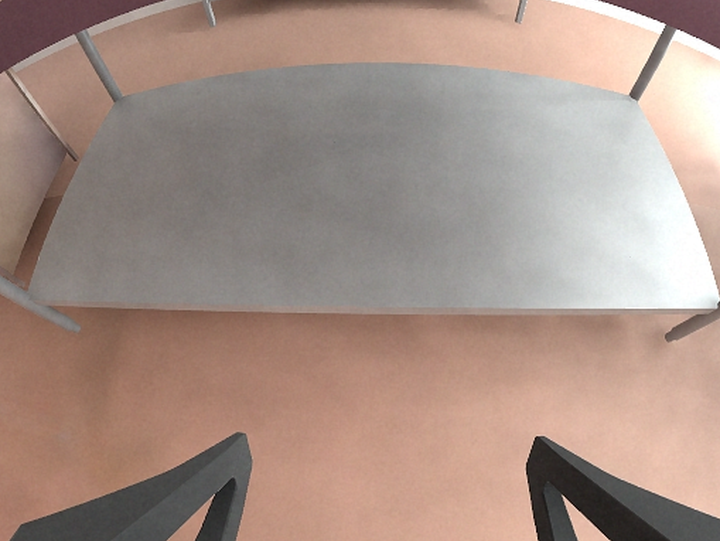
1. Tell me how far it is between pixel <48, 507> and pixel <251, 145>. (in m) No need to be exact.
1.12
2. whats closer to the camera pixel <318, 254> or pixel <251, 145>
pixel <318, 254>
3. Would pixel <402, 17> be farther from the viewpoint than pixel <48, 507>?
Yep
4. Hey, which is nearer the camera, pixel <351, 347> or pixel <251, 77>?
pixel <351, 347>
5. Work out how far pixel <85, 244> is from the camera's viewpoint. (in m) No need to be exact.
0.74
